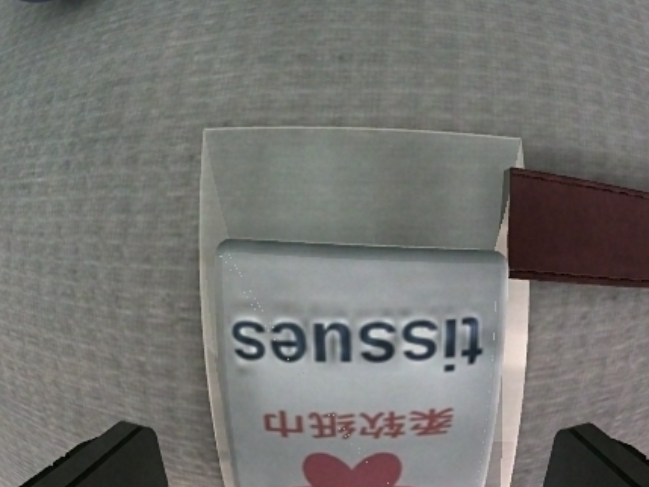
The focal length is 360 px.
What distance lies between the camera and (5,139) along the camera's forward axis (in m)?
0.11

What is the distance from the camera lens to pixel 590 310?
0.305ft

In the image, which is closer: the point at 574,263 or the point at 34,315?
the point at 574,263

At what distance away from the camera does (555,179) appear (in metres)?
0.09

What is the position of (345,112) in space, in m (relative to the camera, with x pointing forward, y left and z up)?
(0.100, -0.006, 0.038)

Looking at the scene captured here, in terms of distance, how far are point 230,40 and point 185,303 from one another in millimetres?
85

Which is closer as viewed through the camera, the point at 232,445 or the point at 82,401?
the point at 232,445

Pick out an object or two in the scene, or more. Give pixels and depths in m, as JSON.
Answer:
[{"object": "white packet", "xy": [392, 271], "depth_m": 0.078}]

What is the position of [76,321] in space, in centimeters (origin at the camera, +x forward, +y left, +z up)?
(10.9, 9.1, -3.0)

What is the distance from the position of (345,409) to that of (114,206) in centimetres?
9.5

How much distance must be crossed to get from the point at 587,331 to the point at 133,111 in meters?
0.17

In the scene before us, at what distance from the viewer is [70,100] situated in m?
0.11

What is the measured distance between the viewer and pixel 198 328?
0.342ft

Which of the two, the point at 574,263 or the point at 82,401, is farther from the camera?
the point at 82,401

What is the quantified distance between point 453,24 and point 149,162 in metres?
0.11

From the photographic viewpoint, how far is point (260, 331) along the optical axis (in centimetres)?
8.1

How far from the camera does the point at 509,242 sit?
8.9 cm

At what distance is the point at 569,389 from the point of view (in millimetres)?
94
